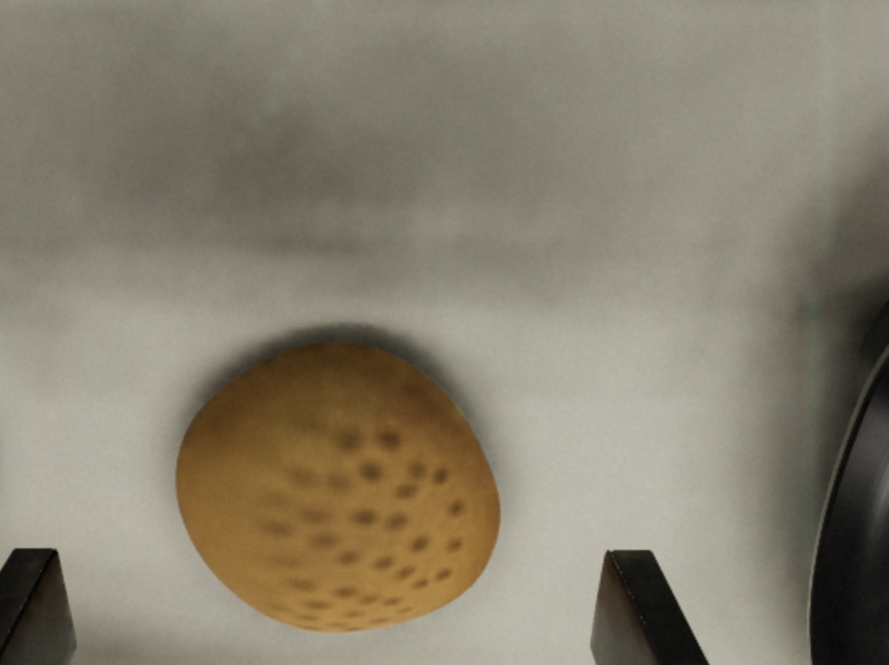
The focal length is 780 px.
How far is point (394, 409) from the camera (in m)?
0.145
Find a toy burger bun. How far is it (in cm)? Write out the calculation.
Position in the image: (321, 480)
Edges: (202, 559), (470, 425)
Size in pixels = √((470 - 202)² + (559 - 425)²) = 300 px
Real size ≈ 6.1 cm
Depth = focal length × real size / size in pixels = 780 × 6.1 / 300 = 15.9 cm
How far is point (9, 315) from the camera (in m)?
0.154
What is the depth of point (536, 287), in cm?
15.1
